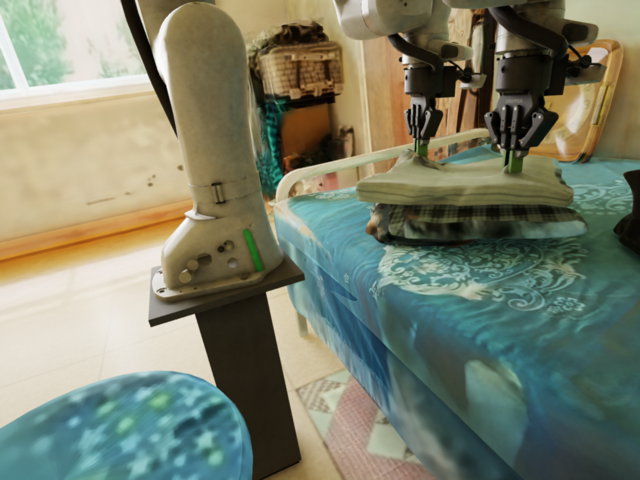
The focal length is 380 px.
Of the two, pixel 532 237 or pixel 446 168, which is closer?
pixel 532 237

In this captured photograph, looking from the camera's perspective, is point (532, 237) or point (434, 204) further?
point (434, 204)

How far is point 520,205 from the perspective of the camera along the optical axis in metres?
0.629

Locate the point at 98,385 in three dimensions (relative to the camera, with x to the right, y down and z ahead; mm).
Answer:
(-238, 156, 406)

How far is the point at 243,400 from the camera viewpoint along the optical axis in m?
0.686

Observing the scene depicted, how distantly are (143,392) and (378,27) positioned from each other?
673 mm

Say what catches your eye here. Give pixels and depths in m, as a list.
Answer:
- folded pale cloth [482, 182]: 0.615 m

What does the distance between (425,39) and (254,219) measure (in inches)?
18.25

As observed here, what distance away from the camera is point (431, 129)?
756 mm

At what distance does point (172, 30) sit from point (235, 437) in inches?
17.13

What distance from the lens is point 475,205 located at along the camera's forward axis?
2.100 ft

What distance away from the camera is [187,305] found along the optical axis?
557 millimetres

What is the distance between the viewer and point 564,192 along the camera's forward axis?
572mm

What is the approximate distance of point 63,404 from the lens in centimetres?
38.1

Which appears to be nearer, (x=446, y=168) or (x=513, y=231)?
(x=513, y=231)

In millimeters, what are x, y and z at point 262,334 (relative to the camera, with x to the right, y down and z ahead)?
(-101, 166, 660)

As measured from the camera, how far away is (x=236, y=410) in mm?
360

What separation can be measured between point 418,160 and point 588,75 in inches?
12.39
